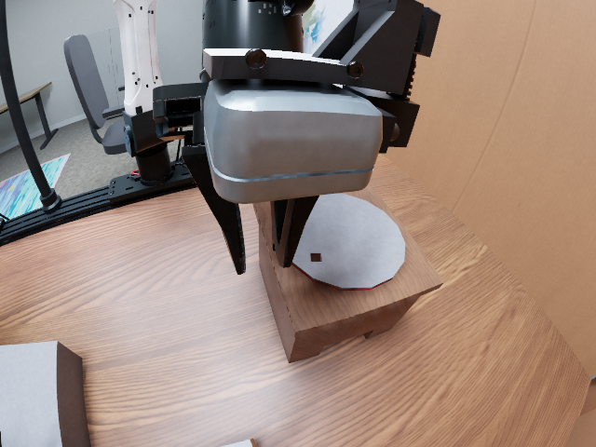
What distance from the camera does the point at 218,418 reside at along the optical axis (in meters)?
0.198

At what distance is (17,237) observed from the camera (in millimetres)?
294

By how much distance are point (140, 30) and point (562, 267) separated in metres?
0.748

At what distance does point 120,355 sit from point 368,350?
29.2cm

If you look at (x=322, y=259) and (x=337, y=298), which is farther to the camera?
(x=322, y=259)

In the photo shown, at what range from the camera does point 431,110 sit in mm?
469

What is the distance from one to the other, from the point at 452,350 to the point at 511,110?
15.94 inches

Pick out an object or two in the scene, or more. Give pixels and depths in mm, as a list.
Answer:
- desk (304, 300): 185 mm

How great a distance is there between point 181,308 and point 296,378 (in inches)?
6.29

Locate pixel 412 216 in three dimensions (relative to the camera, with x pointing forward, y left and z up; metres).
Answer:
(0.461, -0.218, 0.013)

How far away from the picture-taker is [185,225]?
38.5 cm

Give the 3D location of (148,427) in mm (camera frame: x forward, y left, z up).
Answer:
(173, 152, -208)

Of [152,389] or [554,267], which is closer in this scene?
[152,389]

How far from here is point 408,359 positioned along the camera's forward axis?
261 millimetres

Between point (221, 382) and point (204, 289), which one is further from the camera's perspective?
point (204, 289)

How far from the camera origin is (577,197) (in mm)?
236

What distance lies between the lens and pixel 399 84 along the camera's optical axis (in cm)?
6.0

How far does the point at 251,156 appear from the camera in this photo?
48 mm
